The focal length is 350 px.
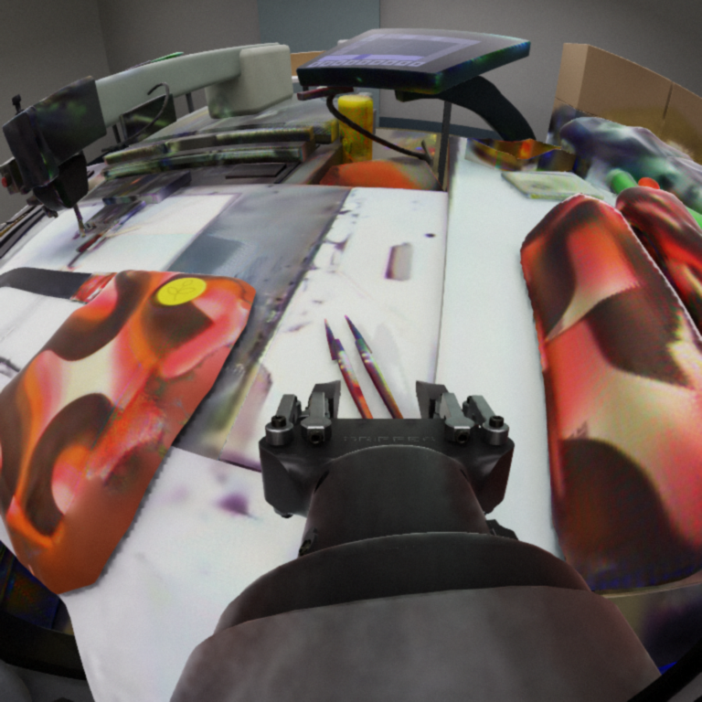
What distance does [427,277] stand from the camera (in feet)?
1.122

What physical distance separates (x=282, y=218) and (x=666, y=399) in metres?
0.443

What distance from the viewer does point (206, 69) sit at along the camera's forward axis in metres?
0.517

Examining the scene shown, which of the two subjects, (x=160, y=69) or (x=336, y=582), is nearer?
(x=336, y=582)

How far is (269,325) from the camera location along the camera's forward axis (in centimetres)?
30.3

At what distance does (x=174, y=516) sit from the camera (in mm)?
193

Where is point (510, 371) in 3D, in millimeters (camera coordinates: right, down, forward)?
(114, 15, 234)

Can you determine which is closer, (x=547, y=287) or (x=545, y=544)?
(x=545, y=544)

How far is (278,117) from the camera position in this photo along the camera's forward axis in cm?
68.2

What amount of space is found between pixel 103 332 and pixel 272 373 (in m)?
0.169

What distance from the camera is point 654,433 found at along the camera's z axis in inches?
5.05

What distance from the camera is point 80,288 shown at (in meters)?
0.351

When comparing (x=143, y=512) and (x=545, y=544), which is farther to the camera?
(x=143, y=512)

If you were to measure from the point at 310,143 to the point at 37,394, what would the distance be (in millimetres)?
603

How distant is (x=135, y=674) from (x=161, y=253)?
0.436 m

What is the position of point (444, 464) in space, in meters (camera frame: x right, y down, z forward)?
(0.024, 0.029, 0.085)

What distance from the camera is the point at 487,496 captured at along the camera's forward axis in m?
0.106
